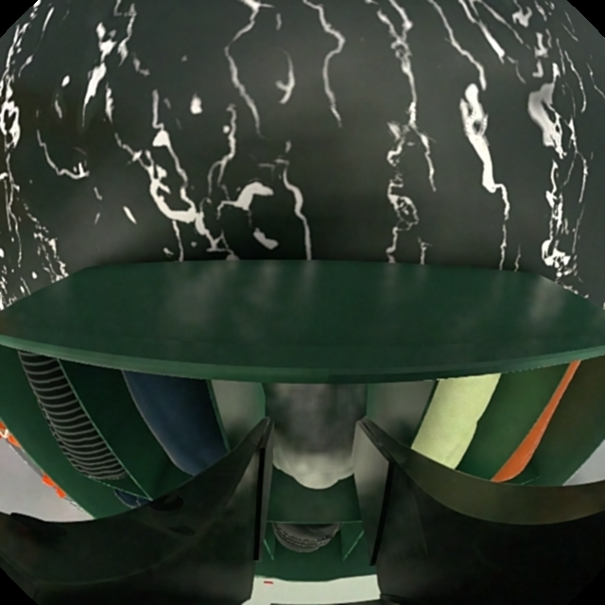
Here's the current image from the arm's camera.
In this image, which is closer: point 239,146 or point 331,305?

point 331,305

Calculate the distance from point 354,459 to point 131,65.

about 20.6cm

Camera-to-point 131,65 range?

about 7.9cm

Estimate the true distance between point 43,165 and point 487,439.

about 28.5cm

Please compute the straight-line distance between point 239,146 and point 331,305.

about 7.9cm

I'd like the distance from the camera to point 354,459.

about 10.1cm

